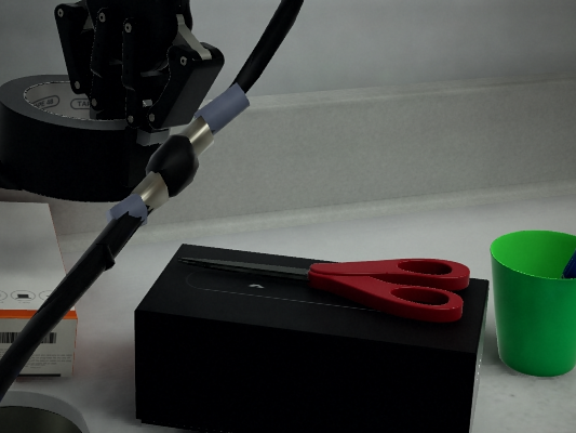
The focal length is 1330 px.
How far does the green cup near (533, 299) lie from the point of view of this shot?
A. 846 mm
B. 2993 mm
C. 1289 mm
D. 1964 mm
A.
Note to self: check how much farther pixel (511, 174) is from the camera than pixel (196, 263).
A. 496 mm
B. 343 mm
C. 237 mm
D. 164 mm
B.
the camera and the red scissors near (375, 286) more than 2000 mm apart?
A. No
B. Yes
A.
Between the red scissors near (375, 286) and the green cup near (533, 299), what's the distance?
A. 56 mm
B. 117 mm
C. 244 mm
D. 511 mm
B.
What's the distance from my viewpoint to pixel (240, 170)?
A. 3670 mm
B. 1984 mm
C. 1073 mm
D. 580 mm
C.
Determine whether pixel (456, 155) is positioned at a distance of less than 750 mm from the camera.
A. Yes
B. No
B.
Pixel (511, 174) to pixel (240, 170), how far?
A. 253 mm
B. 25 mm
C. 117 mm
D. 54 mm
A.
